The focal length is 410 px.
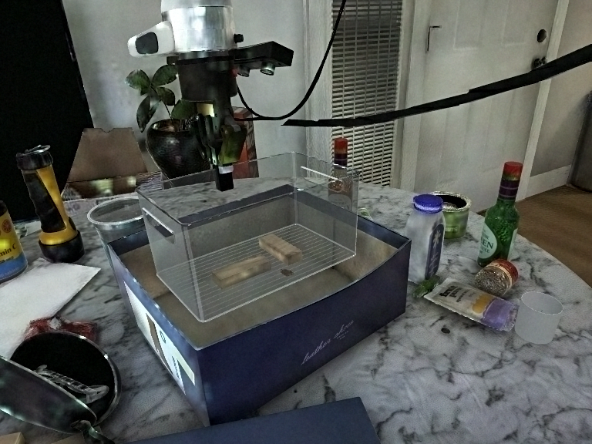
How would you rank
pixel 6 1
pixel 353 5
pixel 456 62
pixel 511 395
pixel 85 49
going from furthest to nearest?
pixel 456 62 → pixel 353 5 → pixel 85 49 → pixel 6 1 → pixel 511 395

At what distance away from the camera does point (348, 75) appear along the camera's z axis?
5.326 ft

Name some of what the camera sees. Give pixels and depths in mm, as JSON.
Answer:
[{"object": "clear container", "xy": [223, 264], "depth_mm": 456}, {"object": "green sauce bottle", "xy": [504, 214], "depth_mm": 632}]

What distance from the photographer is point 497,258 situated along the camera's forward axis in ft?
2.16

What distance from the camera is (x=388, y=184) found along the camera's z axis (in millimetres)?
1923

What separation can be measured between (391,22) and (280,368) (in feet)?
5.14

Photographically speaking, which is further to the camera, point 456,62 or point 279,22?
point 456,62

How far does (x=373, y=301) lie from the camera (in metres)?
0.51

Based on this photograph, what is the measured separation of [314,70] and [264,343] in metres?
1.41

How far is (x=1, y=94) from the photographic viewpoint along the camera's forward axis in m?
1.03

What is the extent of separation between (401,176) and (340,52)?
80.7cm

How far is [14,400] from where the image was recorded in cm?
39.5

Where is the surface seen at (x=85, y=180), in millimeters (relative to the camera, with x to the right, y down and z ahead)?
(-592, -116, 1169)

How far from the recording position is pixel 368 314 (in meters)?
0.52

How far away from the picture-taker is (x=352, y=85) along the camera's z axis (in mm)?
1650

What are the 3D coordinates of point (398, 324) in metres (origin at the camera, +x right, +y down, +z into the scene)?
(0.141, 0.141, 0.566)

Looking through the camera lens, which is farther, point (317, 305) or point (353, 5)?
point (353, 5)

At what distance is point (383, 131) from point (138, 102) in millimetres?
987
